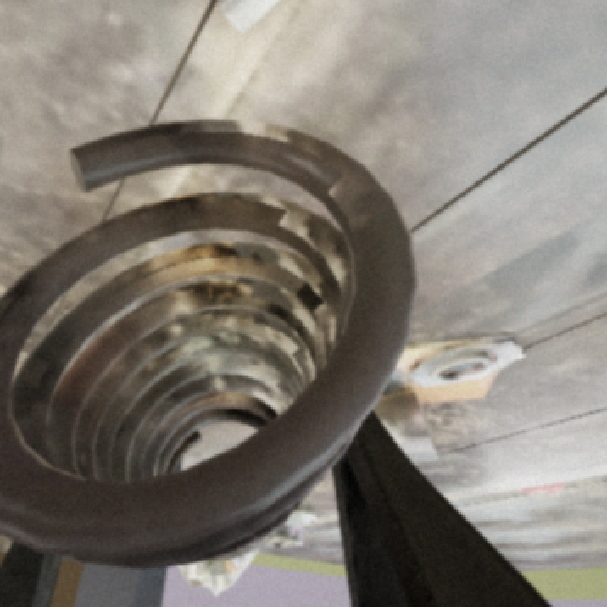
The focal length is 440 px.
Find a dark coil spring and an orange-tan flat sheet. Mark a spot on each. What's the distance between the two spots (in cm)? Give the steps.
Dark coil spring: pixel (90, 487), depth ≈ 4.5 cm
Orange-tan flat sheet: pixel (400, 380), depth ≈ 47.0 cm
Gap in the image plane ≈ 21.9 cm
Depth gap = 47.0 - 4.5 = 42.5 cm
Total distance = √(gap in the image plane² + depth gap²) = √(21.9² + 42.5²) = 47.8 cm
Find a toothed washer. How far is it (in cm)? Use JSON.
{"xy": [438, 365], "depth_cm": 41.7}
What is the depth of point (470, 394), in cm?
48.5
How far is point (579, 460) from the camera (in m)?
0.642
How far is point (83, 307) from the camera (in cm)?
8.2
